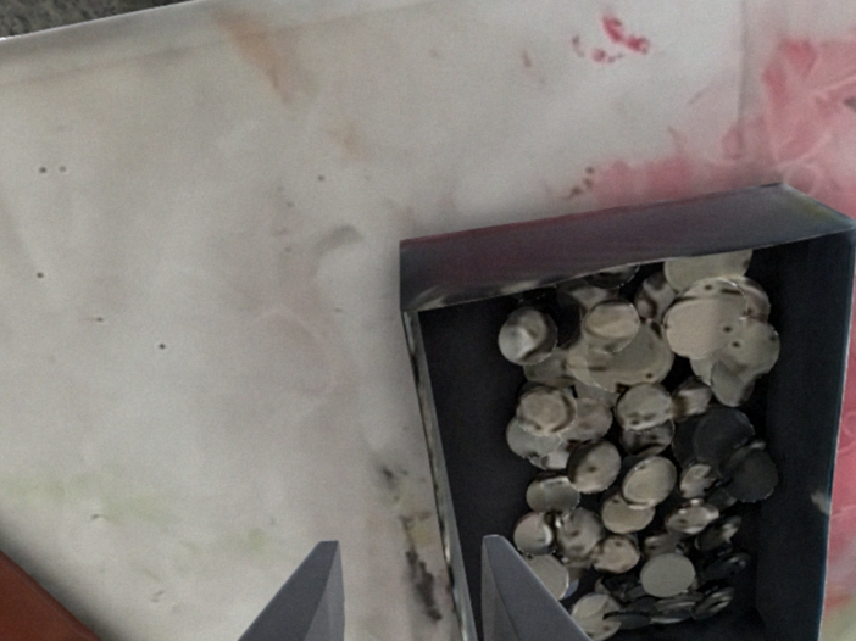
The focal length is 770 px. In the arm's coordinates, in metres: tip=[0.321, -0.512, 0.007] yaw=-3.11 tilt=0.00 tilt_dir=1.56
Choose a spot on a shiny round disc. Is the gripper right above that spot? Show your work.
Shiny round disc: pixel (542, 406)
Going straight down, the gripper lands at: (410, 358)
Offset right in the picture ≈ 0.030 m
Offset up in the picture ≈ -0.009 m
Picture right, in the arm's axes = (cos(yaw), sin(yaw)) = (cos(-3.11), sin(-3.11)) = (-1.000, -0.032)
Picture up, in the arm's axes = (-sin(yaw), cos(yaw)) = (0.032, -1.000)
Move = offset right × picture right + offset up × picture up = 0.030 × (-1.000, -0.032) + (-0.009) × (0.032, -1.000) = (-0.030, 0.008) m
Goal = tip + move = (0.321, -0.512) + (-0.030, 0.008) = (0.291, -0.504) m
Distance to move = √((-0.030)² + 0.008²) = 0.031 m
Lined up (within 0.02 m)? 0.031 ≥ 0.02, so no
